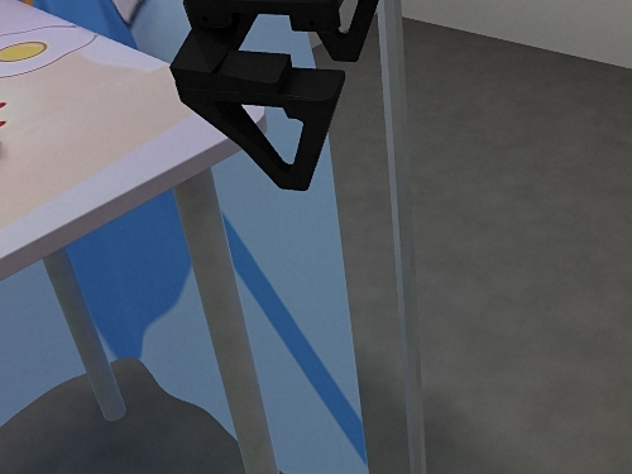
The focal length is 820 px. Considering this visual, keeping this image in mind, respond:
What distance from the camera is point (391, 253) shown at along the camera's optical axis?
5.647ft

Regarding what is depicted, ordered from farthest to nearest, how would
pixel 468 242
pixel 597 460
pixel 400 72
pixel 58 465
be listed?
pixel 468 242 → pixel 58 465 → pixel 597 460 → pixel 400 72

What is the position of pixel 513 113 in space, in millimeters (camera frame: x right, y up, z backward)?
(521, 326, -2139)

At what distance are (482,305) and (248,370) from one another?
0.773m

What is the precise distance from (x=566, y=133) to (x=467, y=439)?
100.1 cm

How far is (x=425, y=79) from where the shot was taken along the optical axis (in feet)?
7.728

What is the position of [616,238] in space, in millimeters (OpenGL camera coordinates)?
(621, -3, -1676)

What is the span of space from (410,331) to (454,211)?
3.132ft

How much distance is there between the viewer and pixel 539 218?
176.1 centimetres

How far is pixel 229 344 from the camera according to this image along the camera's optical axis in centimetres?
86.3

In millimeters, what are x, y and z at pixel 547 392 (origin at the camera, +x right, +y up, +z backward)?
(391, -262, -1370)

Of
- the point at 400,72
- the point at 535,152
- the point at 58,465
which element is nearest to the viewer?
the point at 400,72

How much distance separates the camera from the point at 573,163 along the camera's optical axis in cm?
191.6

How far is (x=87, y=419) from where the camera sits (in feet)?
4.738

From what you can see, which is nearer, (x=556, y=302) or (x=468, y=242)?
(x=556, y=302)

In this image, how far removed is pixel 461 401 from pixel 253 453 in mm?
520

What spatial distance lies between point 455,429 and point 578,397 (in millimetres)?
215

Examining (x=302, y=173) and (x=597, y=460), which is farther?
(x=597, y=460)

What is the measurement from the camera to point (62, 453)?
138.9 centimetres

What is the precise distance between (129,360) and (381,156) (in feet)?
2.735

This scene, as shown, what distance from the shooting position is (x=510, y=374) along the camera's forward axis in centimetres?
141.2

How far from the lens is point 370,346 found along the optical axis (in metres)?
1.505
